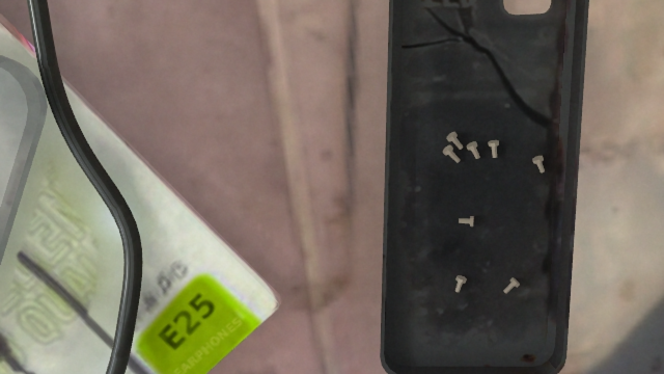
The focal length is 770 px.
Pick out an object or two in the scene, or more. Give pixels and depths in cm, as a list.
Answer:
- black cable (134, 287): 19.0 cm

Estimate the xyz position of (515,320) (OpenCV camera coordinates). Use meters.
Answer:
(0.049, 0.036, 0.206)

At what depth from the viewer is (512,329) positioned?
207mm

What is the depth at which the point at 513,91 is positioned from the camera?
19.7 cm

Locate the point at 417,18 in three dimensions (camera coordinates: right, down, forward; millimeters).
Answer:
(22, -42, 194)

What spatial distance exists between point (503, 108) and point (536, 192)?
0.02 metres

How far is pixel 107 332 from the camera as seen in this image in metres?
0.20

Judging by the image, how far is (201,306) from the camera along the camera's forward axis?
7.76 inches

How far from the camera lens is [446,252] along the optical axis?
203 millimetres

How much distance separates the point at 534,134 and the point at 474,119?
16 mm

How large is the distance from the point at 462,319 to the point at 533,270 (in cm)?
2.3

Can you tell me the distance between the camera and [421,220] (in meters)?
0.20

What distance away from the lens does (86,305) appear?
196 mm

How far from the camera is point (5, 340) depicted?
197 millimetres
